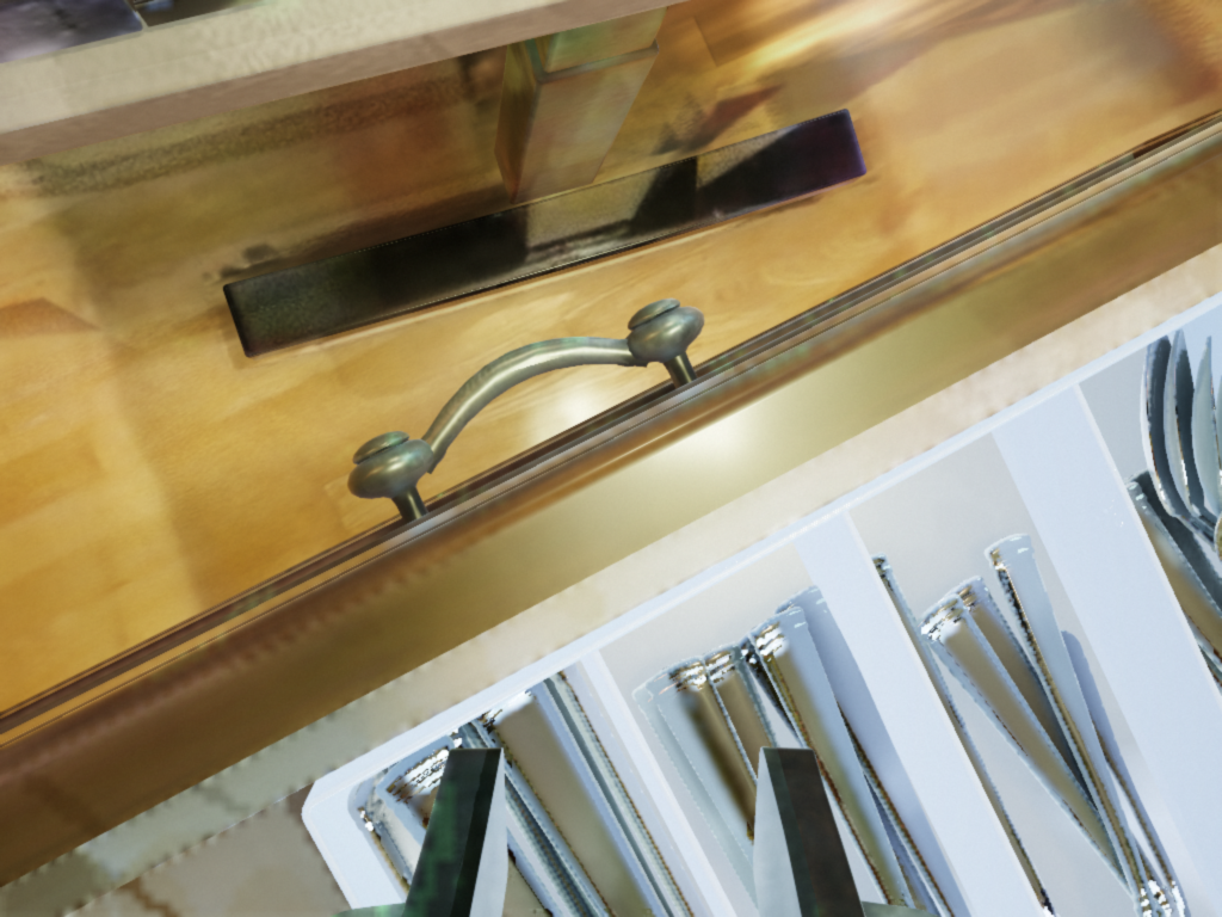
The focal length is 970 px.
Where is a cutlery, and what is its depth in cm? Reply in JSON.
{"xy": [957, 626], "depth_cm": 28.2}
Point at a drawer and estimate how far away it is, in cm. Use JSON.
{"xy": [829, 394], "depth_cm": 17.0}
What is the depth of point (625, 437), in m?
0.17
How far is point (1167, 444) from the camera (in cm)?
28.2
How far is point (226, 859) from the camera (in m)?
0.26
